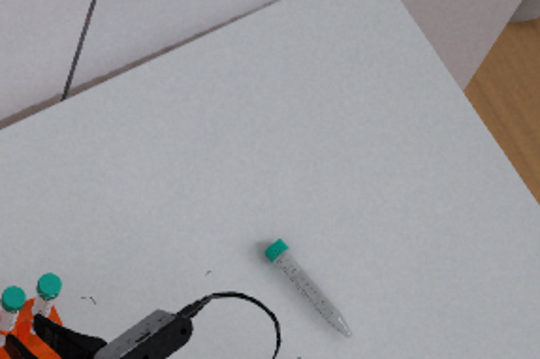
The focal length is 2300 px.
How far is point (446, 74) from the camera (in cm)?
237.8
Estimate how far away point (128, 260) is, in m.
2.264
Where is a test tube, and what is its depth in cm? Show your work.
Position in the image: (307, 284)
Opposite edges: (280, 255), (351, 338)
Size in pixels = √((351 - 280)² + (338 - 255)²) = 109 px
Actual size ≈ 10.7 cm
Depth = focal length × actual size / size in pixels = 2300 × 10.7 / 109 = 225.8 cm
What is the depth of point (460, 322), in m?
2.285
